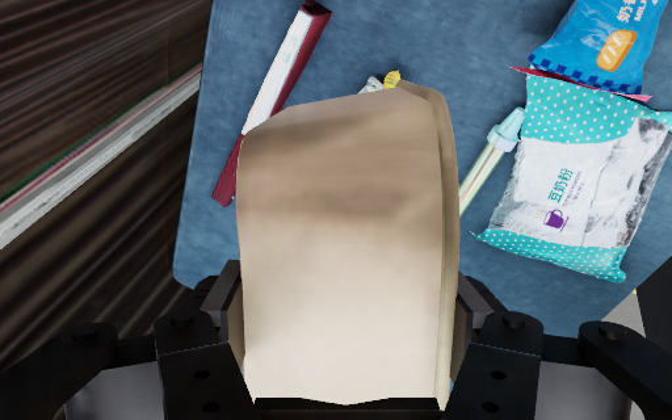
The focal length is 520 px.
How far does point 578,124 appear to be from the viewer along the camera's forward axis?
1.701ft

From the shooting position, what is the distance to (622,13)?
1.376ft

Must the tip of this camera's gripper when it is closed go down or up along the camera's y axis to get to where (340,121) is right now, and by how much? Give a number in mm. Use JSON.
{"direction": "up", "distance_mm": 49}

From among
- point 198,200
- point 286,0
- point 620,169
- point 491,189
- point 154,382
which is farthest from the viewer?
point 198,200

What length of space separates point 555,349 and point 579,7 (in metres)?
0.41

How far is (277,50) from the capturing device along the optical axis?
1.971 ft

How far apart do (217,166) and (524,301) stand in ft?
1.51

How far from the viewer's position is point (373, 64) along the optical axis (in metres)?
0.58

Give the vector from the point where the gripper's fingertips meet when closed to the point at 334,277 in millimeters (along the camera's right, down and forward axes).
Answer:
(-2, -8, -22)

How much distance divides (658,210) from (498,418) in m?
0.60

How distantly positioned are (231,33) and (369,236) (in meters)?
0.54

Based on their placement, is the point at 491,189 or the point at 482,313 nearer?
the point at 482,313

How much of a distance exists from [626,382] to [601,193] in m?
0.51

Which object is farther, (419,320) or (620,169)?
(620,169)

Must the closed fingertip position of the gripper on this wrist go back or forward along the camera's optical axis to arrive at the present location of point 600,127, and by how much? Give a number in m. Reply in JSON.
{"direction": "forward", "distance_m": 0.358}

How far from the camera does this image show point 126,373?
10.4 cm

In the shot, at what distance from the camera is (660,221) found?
0.58m

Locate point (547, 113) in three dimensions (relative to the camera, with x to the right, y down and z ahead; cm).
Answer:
(21.3, -9.7, 52.3)

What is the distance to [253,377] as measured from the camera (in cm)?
14.4

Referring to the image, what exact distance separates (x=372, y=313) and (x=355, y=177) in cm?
3.5

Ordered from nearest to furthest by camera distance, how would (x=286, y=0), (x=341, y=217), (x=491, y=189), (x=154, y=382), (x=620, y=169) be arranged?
(x=154, y=382) < (x=341, y=217) < (x=620, y=169) < (x=286, y=0) < (x=491, y=189)

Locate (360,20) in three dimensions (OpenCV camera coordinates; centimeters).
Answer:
(2.6, -20.1, 55.2)

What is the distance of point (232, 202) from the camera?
2.493 ft

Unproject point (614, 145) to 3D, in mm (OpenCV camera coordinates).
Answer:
(274, -64, 512)

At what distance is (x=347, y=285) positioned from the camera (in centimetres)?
13.2

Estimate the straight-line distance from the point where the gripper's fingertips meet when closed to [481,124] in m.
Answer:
0.47

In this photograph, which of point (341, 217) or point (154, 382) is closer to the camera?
point (154, 382)
